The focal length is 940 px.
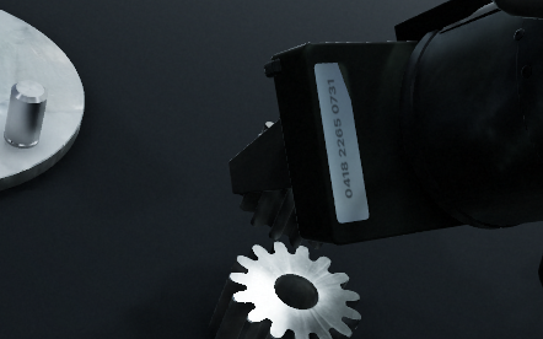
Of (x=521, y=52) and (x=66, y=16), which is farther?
(x=66, y=16)

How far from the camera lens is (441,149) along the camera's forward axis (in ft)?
0.758

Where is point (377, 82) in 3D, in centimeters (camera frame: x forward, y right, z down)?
(24.3, 2.8, -2.2)

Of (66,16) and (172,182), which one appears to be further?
(66,16)

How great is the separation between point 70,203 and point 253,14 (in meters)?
0.206

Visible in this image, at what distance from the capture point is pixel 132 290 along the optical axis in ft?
1.169

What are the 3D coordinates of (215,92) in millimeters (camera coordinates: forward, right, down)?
(472, -28, -39)

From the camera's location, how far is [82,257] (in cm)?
36.2

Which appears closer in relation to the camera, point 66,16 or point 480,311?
point 480,311

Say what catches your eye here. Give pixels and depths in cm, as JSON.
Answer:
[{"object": "round plate", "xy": [20, 107], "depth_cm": 37.3}, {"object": "larger silver gear", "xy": [296, 323], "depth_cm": 32.7}]

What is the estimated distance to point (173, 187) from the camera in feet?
1.340

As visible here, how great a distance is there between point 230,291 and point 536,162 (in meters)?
0.154

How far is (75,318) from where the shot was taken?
1.109 ft

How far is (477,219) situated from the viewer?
244 millimetres

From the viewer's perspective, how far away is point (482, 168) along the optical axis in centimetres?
22.4

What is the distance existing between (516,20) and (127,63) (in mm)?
284

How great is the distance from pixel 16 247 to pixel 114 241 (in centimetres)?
3.8

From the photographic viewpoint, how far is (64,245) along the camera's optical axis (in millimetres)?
364
